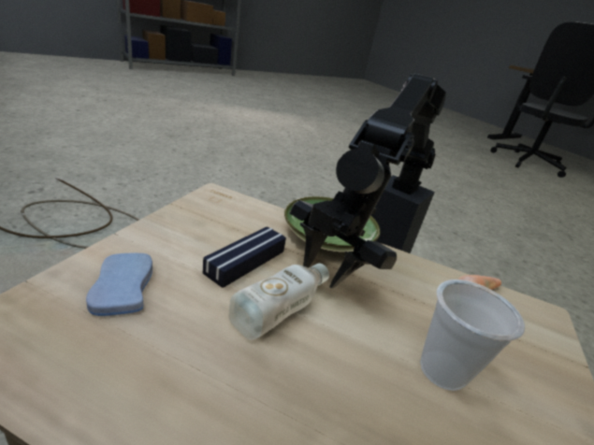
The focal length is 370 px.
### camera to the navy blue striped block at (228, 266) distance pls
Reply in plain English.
The navy blue striped block at (228, 266) sits 0.577 m from the camera.

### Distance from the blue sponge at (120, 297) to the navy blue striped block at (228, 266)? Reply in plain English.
The blue sponge at (120, 297) lies at a distance from the navy blue striped block at (228, 266) of about 0.158 m.

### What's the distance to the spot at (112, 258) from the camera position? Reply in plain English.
The spot at (112, 258) is at a depth of 0.571 m.

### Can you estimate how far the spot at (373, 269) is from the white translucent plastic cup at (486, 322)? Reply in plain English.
The white translucent plastic cup at (486, 322) and the spot at (373, 269) are 0.237 m apart.

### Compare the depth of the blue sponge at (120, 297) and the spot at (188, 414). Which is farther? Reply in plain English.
Of the blue sponge at (120, 297) and the spot at (188, 414), the one sitting further away is the blue sponge at (120, 297).

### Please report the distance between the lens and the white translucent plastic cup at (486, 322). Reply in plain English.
The distance between the lens and the white translucent plastic cup at (486, 322) is 0.491 m.

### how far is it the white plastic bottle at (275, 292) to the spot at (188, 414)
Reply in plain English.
Measured point to point, the white plastic bottle at (275, 292) and the spot at (188, 414) are 0.181 m apart.

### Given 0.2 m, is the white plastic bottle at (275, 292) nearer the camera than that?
no

